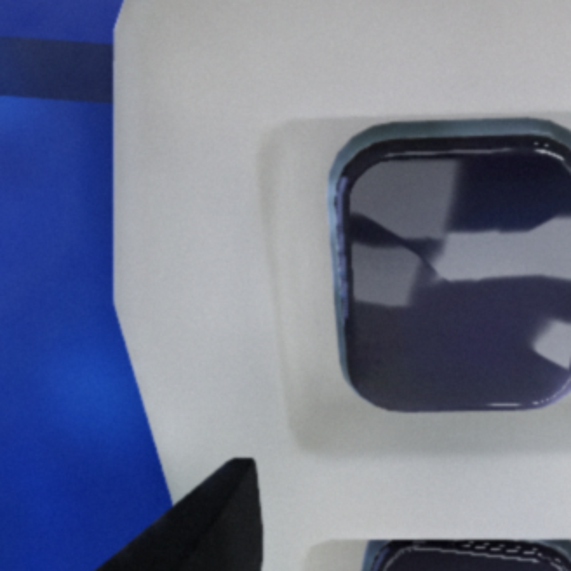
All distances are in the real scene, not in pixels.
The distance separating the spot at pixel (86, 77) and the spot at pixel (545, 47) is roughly 10.4 cm.
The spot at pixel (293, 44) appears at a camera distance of 12.7 cm.
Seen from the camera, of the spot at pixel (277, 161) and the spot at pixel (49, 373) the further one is the spot at pixel (49, 373).
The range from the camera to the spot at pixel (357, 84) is 12.8 cm.
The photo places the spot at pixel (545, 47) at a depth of 12.2 cm.
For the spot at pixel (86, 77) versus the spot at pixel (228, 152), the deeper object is the spot at pixel (86, 77).
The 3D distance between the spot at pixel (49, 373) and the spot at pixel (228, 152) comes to 9.9 cm.
